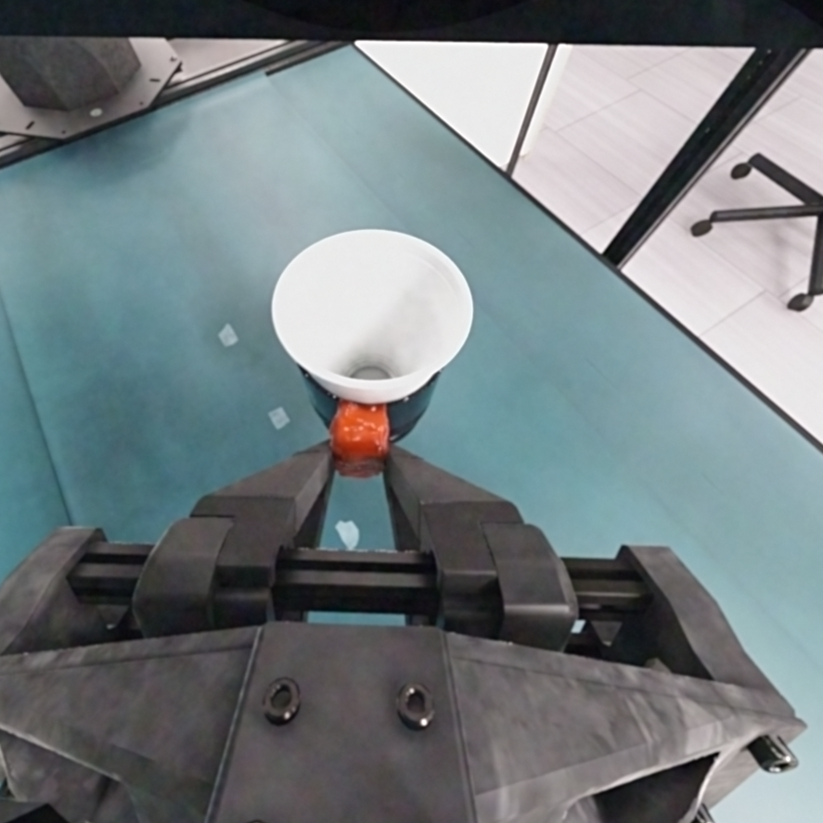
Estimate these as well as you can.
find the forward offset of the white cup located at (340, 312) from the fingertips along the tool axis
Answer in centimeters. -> around 5.5 cm
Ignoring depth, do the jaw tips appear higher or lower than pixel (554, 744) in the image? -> higher
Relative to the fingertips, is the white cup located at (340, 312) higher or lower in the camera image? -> higher
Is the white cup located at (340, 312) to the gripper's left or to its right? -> left
